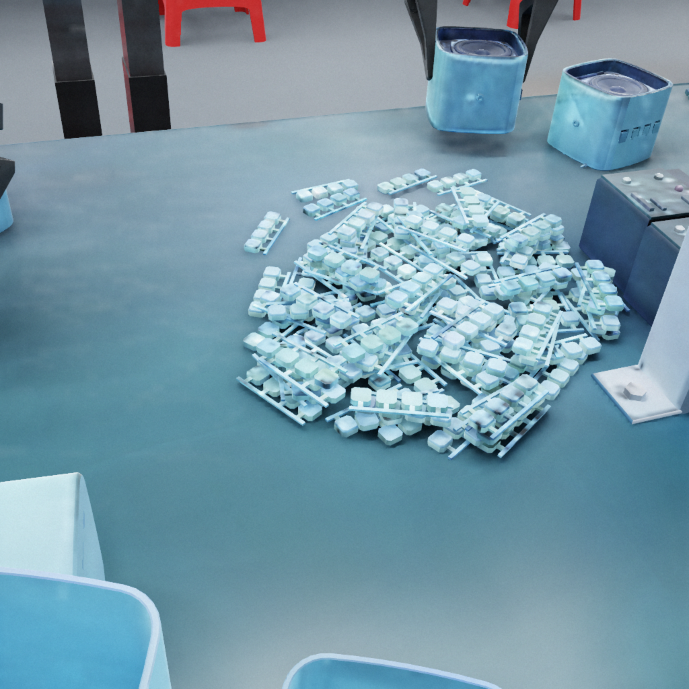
Input: Which is further off, pixel x=200, y=195 or pixel x=52, y=397?
Output: pixel x=200, y=195
Input: What's the camera's distance to the blue speaker box @ x=486, y=72? [mm]
Output: 641
Input: What's the as-the-crow-flies distance from the button strip @ x=273, y=219 to the blue speaker box @ x=486, y=72? [mm]
Output: 214
